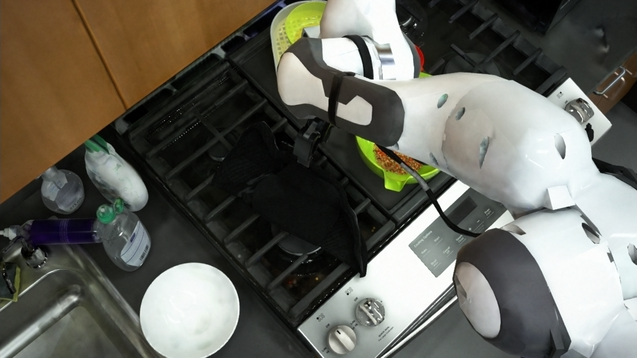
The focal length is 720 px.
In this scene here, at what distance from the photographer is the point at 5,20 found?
0.689m

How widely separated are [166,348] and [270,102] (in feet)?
1.757

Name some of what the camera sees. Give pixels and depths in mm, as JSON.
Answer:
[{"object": "clear dish soap bottle", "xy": [120, 234], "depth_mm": 1232}, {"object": "green bowl", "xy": [366, 156], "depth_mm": 1268}, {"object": "white bowl", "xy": [173, 311], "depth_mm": 1318}, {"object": "stove knob", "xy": [368, 310], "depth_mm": 1238}, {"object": "stove grate", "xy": [191, 197], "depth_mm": 1327}, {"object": "black cloth", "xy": [323, 203], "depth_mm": 1290}]

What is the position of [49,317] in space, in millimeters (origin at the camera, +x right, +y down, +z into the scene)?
(-547, 282, 1459)

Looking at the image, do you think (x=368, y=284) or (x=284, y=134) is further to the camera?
(x=284, y=134)

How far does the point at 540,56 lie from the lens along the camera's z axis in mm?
1471

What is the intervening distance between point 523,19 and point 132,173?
0.905m

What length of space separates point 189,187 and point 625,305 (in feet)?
2.996

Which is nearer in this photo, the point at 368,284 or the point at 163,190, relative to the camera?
the point at 368,284

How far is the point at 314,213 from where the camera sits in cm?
128.5

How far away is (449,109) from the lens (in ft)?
2.233

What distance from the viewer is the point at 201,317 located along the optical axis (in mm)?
1323

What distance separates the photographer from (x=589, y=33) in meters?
1.596

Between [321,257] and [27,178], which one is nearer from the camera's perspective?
[27,178]

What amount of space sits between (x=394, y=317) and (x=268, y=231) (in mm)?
282

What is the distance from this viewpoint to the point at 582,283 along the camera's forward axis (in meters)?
0.574

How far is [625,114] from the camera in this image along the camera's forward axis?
8.201 ft

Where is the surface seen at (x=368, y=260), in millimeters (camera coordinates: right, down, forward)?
(90, 148, 1311)
